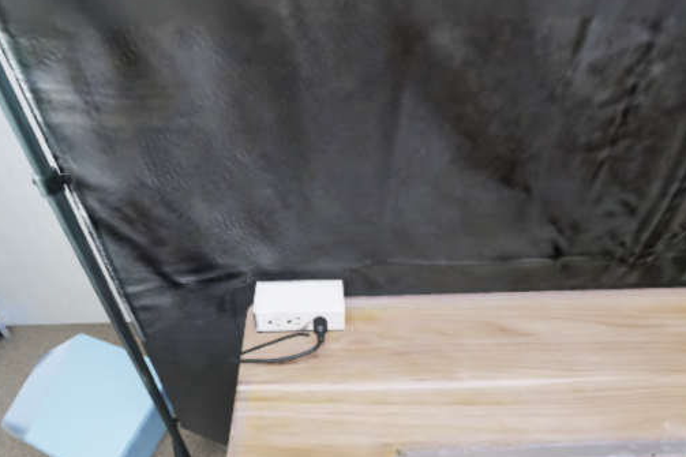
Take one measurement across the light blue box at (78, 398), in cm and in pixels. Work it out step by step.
True size: about 45.3 cm
Edges: (31, 372), (157, 443)
Apparent size = sqrt((157 - 31)^2 + (443 - 372)^2) = 145 px
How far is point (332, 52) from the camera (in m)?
0.457
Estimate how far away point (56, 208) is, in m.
0.553
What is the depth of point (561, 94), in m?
0.515
